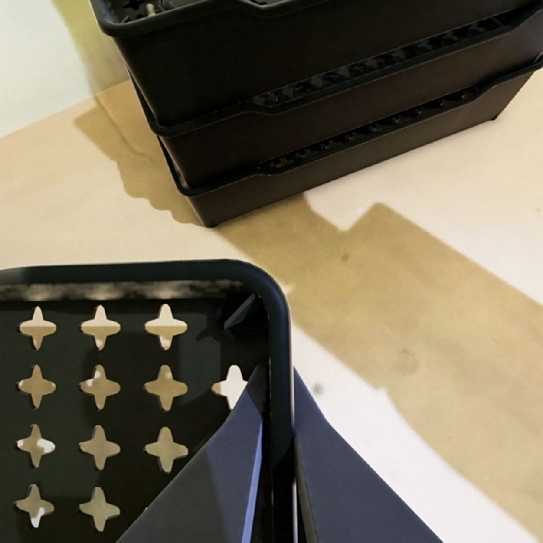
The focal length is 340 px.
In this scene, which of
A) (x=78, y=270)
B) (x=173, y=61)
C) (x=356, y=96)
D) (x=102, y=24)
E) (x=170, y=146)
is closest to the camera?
(x=78, y=270)

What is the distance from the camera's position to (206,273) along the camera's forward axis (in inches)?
2.72

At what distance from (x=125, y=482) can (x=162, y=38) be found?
0.609 ft

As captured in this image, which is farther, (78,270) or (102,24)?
(102,24)

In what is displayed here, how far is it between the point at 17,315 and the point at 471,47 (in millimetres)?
313

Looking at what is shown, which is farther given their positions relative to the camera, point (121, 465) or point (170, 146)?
point (170, 146)

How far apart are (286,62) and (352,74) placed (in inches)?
4.68

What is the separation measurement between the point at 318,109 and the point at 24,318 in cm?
20.5

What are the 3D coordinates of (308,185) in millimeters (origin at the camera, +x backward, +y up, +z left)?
(-305, 77, -33)

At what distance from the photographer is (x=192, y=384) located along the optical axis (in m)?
0.122

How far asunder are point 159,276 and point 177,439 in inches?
3.12

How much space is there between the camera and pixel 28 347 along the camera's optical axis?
129 millimetres

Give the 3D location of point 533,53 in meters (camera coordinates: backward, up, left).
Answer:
(-0.276, 0.176, -0.211)

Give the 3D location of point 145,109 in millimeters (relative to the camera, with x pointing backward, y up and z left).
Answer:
(-203, 96, 75)

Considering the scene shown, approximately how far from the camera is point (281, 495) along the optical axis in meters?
0.065

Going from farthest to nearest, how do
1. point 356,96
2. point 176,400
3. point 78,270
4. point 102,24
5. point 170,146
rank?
point 356,96, point 170,146, point 102,24, point 176,400, point 78,270

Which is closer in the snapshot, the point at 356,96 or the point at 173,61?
the point at 173,61

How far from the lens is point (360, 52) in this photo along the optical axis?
21.0 cm

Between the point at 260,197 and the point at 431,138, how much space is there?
0.174 metres

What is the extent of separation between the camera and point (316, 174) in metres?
0.294

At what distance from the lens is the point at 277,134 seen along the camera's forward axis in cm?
23.6

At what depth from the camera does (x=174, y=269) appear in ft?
0.229

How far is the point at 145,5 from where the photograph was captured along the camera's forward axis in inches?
9.62
